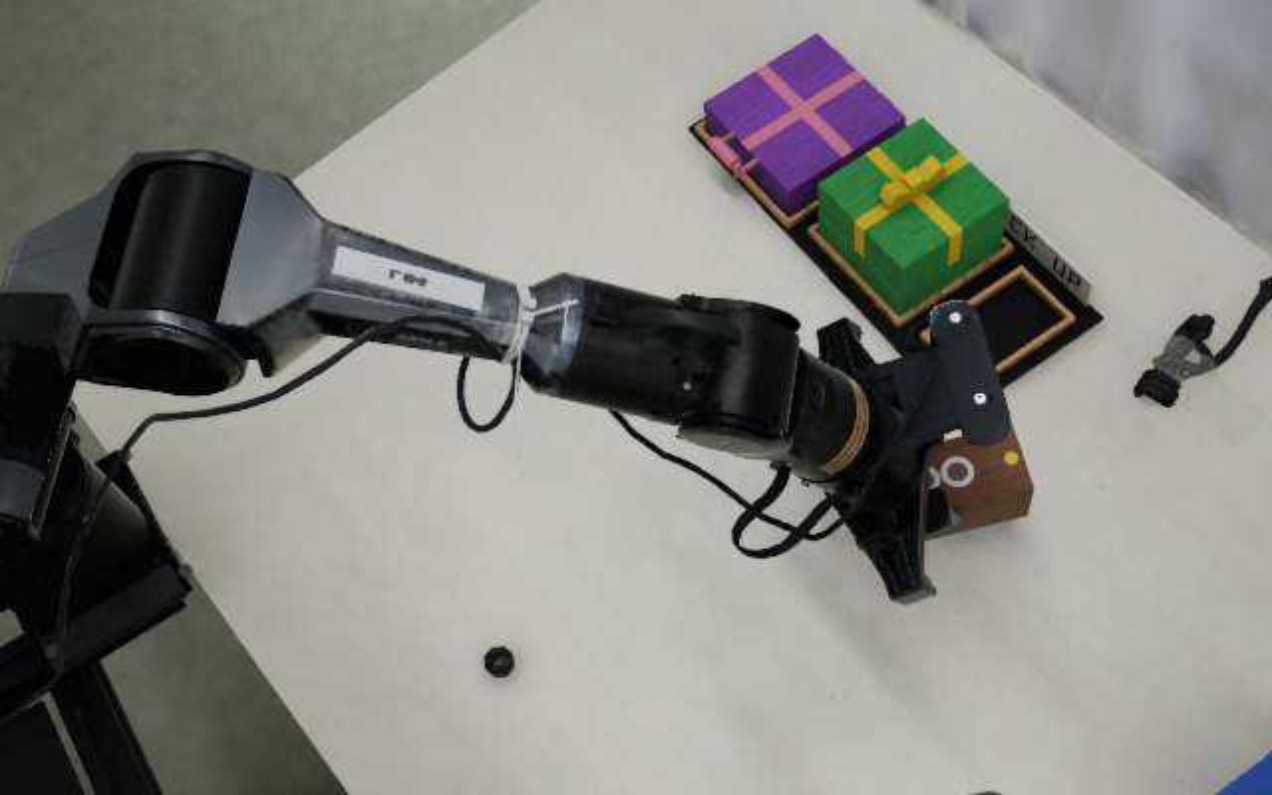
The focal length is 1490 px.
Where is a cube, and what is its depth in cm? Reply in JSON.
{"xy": [941, 209], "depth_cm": 98.0}
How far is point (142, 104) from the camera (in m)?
2.24
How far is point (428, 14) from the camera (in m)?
2.26
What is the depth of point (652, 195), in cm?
109.9
